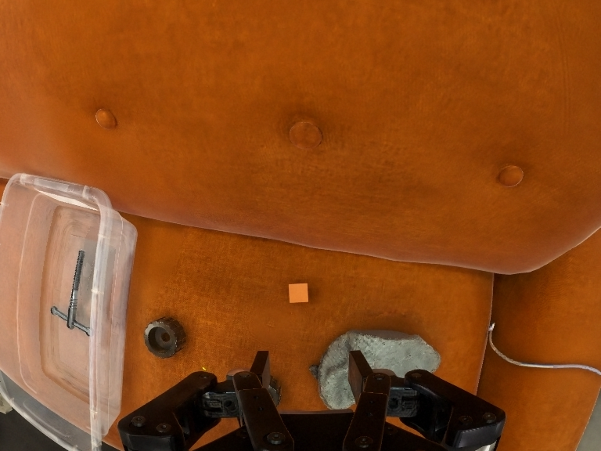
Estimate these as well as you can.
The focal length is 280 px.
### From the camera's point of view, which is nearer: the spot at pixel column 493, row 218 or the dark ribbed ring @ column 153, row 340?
The spot at pixel column 493, row 218.

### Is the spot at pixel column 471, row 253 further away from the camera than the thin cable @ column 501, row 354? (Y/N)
N.

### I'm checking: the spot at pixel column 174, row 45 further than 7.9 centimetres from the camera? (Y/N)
Y.

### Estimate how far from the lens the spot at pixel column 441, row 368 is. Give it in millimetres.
374 millimetres.

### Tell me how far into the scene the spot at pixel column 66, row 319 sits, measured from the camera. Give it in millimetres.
371 millimetres.

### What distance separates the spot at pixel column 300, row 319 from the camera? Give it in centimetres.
39 centimetres.

